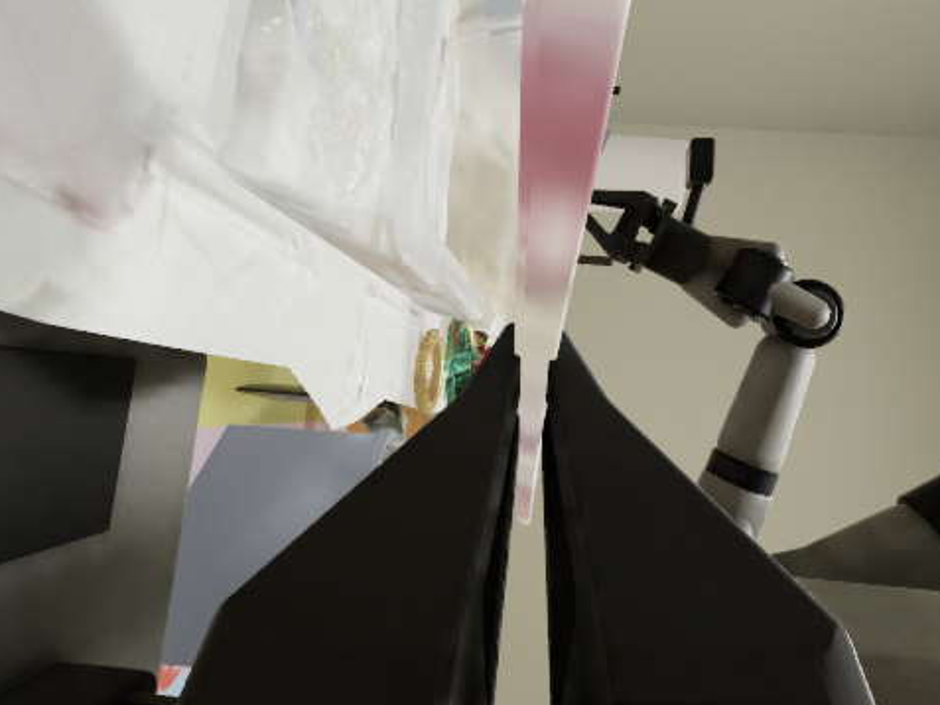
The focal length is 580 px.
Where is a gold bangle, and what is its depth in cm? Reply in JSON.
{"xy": [432, 339], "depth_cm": 67.0}
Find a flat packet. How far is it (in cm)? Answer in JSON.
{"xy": [554, 184], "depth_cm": 7.1}
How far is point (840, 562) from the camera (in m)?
0.530
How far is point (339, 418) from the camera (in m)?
0.437
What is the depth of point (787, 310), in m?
0.512
